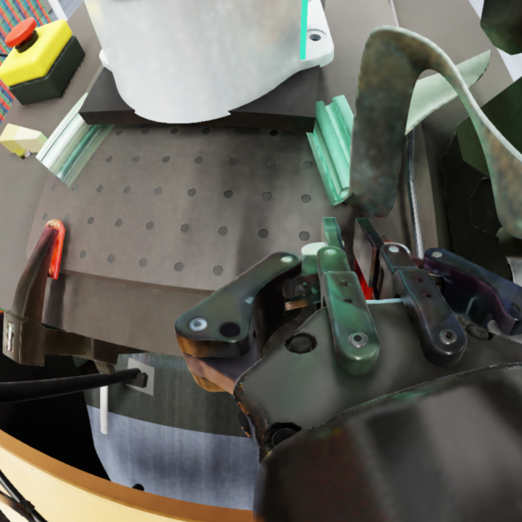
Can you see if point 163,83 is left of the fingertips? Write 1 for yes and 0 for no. 1
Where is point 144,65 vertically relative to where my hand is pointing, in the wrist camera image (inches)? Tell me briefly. Should be 3.8 inches up.
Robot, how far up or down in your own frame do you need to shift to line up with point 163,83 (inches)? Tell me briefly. Move 3.4 inches up.
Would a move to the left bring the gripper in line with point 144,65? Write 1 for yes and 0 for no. 1
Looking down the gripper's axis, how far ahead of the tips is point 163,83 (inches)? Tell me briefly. Approx. 0.6 inches.
